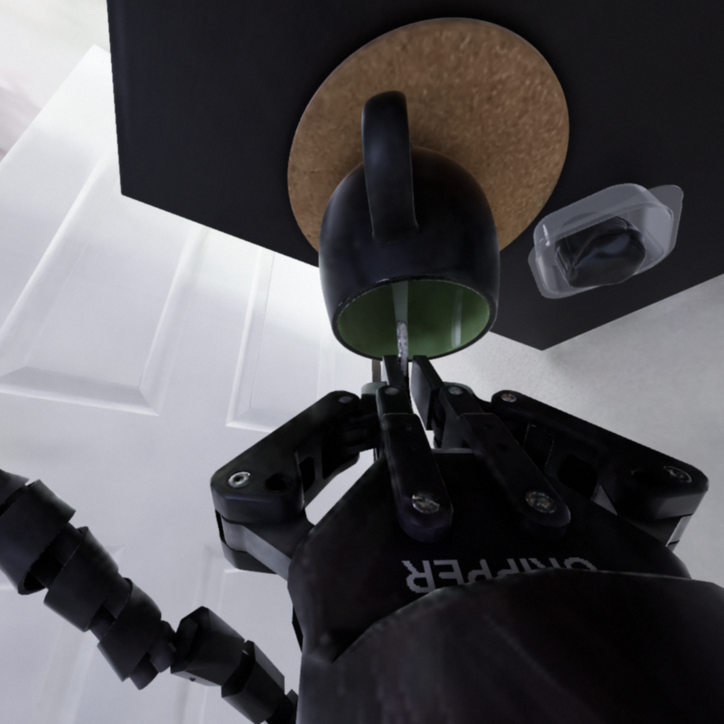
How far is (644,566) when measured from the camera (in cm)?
6.7

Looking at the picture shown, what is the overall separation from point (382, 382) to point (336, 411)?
0.038 m

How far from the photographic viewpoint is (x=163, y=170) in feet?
0.697

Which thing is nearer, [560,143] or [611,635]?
[611,635]

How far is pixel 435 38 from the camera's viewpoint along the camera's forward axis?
14.8 centimetres

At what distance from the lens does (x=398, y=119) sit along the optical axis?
0.117m

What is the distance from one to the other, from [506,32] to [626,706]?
0.731 feet

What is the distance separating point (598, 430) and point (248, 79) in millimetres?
229

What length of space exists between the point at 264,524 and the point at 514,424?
0.298 feet

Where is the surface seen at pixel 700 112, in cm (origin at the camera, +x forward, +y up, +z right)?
(18.9, 14.6, 19.6)

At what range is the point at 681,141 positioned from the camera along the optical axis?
0.204 metres

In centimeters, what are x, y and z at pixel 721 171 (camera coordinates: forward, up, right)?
(22.3, 13.0, 24.5)

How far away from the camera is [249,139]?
0.643ft

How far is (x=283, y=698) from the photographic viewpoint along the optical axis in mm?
75

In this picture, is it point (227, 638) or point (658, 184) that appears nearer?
point (227, 638)

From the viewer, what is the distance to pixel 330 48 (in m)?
0.158

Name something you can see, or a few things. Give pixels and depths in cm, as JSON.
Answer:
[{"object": "black mug", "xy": [389, 217], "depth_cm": 13.1}]

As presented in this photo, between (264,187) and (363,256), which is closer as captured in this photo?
(363,256)
